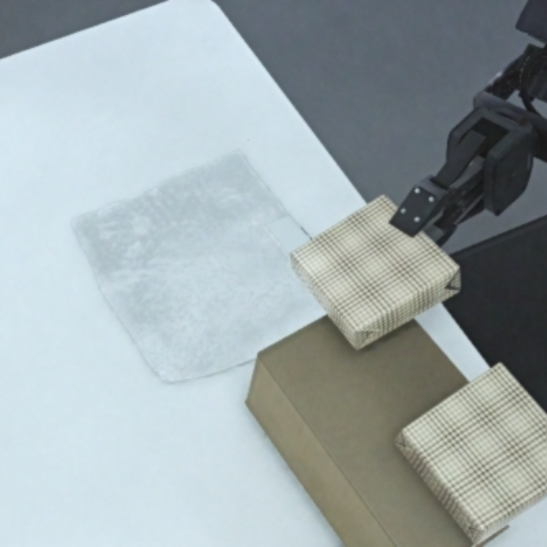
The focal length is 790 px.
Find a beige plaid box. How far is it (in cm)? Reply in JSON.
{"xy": [354, 257], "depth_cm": 66.0}
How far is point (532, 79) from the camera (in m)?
0.725
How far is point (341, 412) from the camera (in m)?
0.649
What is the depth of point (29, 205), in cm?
91.1
